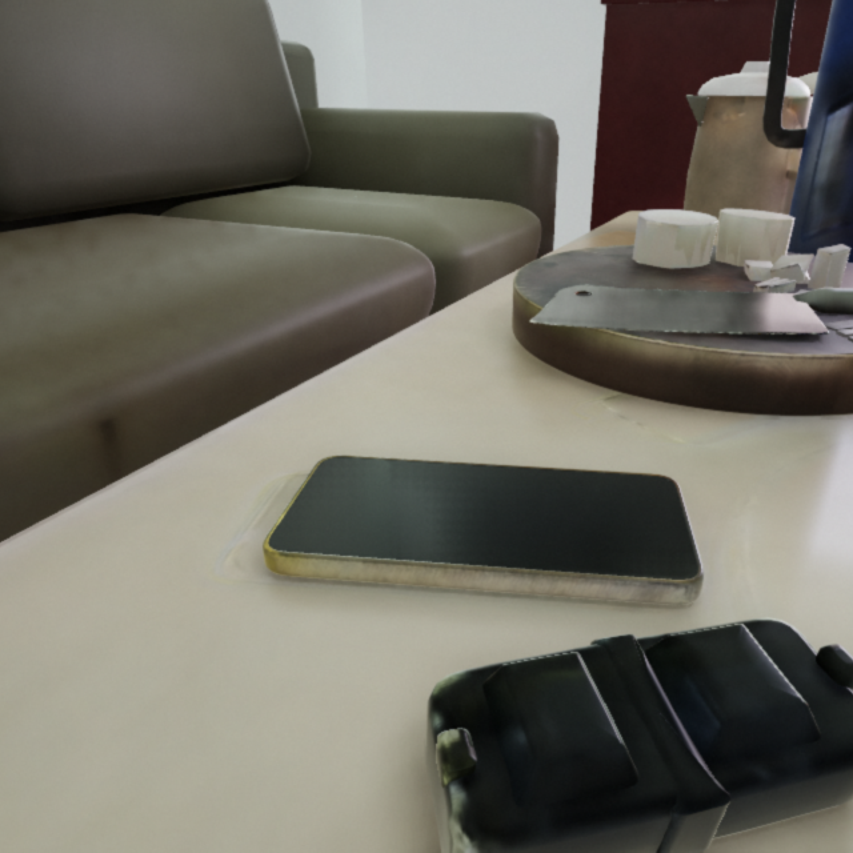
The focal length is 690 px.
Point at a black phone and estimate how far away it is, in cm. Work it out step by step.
Location: (463, 512)
Endpoints: (283, 510), (695, 542)
Span in the image = √((695 - 283)² + (542 - 510)²) = 413 px
True span ≈ 16.3 cm
Depth = focal length × true span / span in the image = 690 × 16.3 / 413 = 27.2 cm
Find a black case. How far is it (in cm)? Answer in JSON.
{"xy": [652, 733], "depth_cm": 17.0}
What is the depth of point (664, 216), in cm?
57.5
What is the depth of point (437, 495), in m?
0.293
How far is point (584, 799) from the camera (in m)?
0.153
